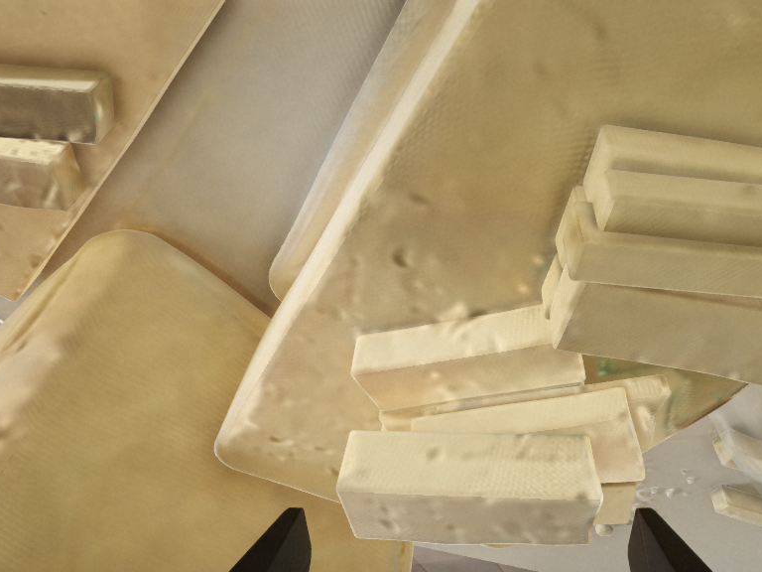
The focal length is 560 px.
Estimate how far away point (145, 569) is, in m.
0.157
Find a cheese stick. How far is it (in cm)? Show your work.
Location: (409, 497)
Edges: (336, 486), (602, 491)
Size in the image = √((602 − 336)² + (491 − 486)²) = 266 px
True size ≈ 5.0 cm
Depth = focal length × true size ÷ size in the image = 560 × 5.0 ÷ 266 = 10.5 cm
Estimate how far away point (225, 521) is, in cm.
18.2
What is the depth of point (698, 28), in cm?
8.5
